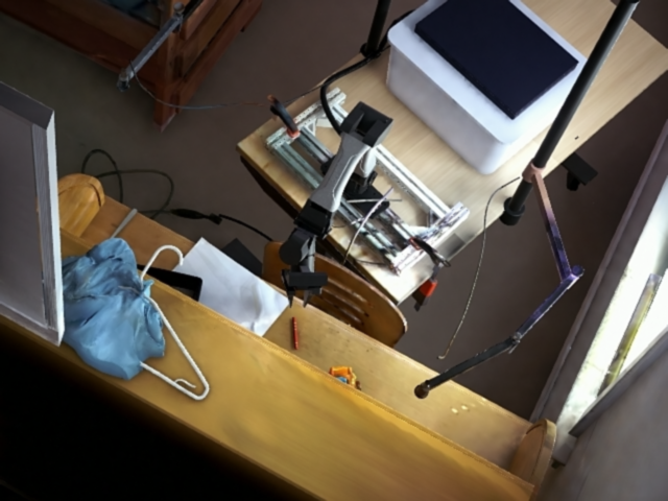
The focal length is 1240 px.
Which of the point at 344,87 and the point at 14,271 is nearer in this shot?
the point at 14,271

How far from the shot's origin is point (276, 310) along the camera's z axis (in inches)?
120.88

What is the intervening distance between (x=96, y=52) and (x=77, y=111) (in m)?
0.20

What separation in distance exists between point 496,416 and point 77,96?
6.368ft

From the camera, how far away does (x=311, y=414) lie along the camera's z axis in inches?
98.78

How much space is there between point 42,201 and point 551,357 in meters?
2.39

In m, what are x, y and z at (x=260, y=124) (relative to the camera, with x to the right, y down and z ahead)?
(-0.252, -0.431, 4.249)

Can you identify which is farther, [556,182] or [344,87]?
[556,182]

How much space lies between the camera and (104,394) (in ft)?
8.39

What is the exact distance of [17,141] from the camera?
6.021ft

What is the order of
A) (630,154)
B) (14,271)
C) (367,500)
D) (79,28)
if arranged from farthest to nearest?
(630,154) → (79,28) → (367,500) → (14,271)

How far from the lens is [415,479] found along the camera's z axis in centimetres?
248.1

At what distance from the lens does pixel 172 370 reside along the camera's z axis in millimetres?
2505

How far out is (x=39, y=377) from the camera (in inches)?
105.32

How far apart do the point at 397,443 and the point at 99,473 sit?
3.022ft

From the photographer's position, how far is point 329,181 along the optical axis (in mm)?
2836

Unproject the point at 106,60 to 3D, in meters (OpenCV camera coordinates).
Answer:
(-0.760, -0.638, 4.155)
